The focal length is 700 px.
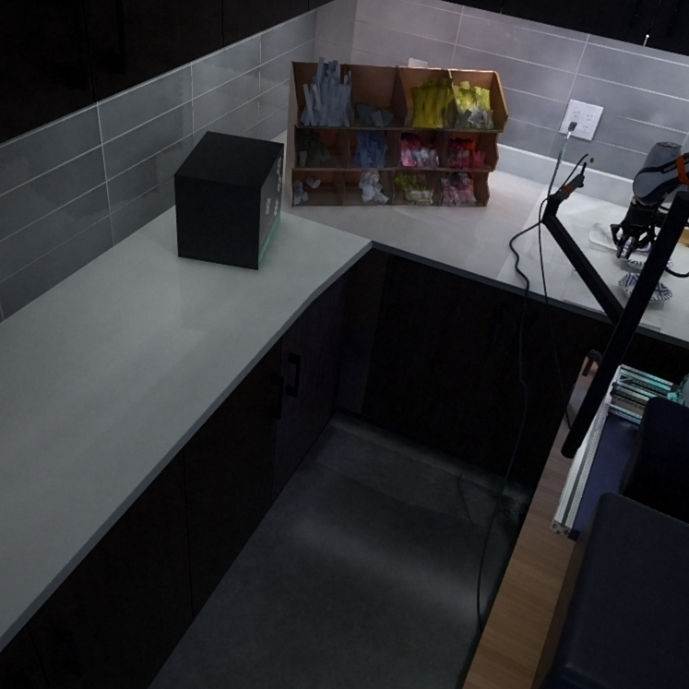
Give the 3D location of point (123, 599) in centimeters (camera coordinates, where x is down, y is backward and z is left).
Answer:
(54.0, -148.0, 46.9)

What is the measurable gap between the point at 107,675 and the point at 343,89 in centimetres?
166.9

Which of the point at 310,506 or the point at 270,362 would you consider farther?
the point at 310,506

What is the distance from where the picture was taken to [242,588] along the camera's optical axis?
2139mm

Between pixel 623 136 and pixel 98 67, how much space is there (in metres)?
1.86

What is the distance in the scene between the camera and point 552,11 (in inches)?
78.40

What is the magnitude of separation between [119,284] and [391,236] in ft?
2.74

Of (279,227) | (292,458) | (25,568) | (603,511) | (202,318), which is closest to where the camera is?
(25,568)

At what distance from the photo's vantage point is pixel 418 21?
2.49 m

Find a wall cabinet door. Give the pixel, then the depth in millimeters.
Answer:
(141, 6), 1249 millimeters

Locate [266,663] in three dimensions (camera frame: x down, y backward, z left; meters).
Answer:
(0.902, -1.970, 0.221)

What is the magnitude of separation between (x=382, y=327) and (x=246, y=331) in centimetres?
71.6

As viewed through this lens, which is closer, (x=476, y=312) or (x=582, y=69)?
(x=476, y=312)

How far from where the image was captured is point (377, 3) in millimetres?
2513

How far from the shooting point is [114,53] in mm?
1212

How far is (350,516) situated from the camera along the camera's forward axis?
2.39 meters

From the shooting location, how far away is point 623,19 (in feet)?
6.33

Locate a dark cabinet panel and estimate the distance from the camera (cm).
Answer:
(441,366), 233.9 cm

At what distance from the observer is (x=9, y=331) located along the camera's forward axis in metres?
1.65
